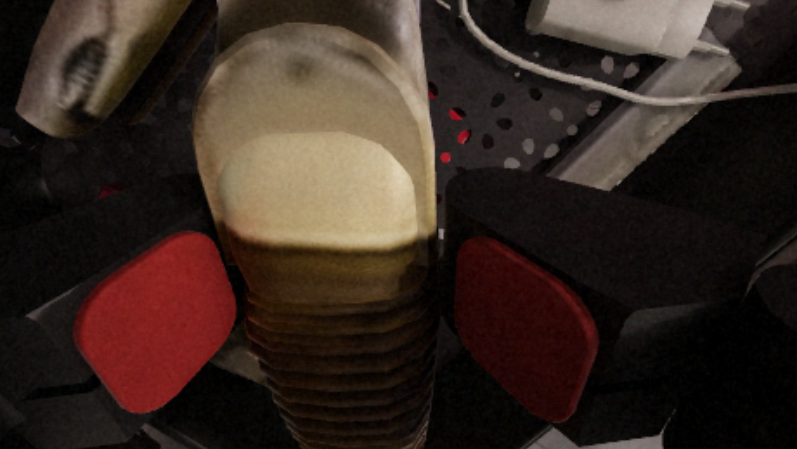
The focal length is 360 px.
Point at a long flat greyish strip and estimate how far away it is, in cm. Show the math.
Position in the image: (617, 137)
Edges: (599, 111), (643, 161)
Apparent size = sqrt((643 - 599)^2 + (161 - 111)^2) = 67 px
True size: about 3.2 cm
Depth = focal length * true size / apparent size = 360 * 3.2 / 67 = 17.2 cm
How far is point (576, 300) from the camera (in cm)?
5.6
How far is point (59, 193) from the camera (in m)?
0.184
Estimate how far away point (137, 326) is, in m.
0.069
